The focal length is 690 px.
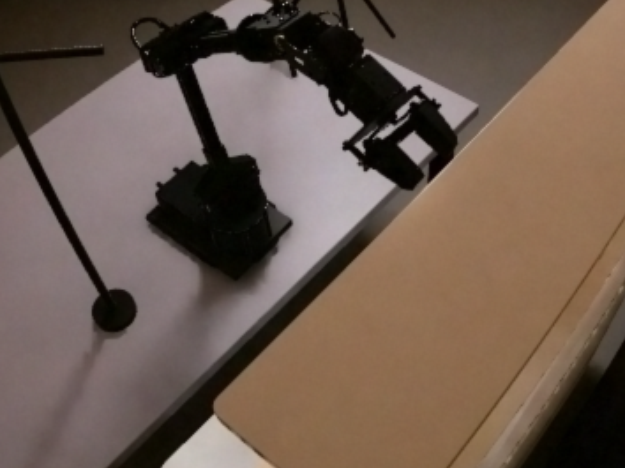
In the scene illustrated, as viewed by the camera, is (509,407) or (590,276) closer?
(509,407)

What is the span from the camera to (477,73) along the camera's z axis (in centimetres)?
194.4

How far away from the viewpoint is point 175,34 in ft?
2.66

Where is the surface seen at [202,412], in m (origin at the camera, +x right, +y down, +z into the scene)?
(-0.231, 0.366, 1.379)

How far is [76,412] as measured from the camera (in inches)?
36.40

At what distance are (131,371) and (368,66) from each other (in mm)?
611

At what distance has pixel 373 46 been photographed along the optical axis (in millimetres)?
2050

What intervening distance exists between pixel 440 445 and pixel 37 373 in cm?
78.8

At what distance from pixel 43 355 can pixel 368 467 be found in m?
0.78

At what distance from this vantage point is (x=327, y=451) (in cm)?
34.9

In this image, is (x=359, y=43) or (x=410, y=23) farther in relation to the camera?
(x=410, y=23)

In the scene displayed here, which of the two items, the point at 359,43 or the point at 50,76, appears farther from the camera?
the point at 50,76

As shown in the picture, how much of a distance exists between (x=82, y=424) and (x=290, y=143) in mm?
593

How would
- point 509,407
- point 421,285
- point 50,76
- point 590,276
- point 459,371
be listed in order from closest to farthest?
point 459,371
point 421,285
point 509,407
point 590,276
point 50,76

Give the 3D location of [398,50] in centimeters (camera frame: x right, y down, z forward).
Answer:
(25.6, -55.9, 203.2)

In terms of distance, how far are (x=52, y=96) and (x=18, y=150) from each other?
0.85 m

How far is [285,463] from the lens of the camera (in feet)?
1.14

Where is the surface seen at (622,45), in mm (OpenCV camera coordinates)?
(264, -160, 531)

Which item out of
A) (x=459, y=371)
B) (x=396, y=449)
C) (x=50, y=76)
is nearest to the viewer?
(x=396, y=449)

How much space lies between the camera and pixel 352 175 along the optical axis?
1.15 metres

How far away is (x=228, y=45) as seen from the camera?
70.7cm

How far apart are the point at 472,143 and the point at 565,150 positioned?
0.07 meters

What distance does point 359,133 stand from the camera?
555 millimetres
